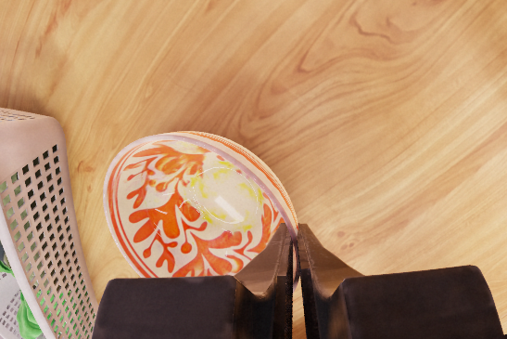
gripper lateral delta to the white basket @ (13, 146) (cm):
left: 19.4
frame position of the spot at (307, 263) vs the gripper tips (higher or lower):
lower
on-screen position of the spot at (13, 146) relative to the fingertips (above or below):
above
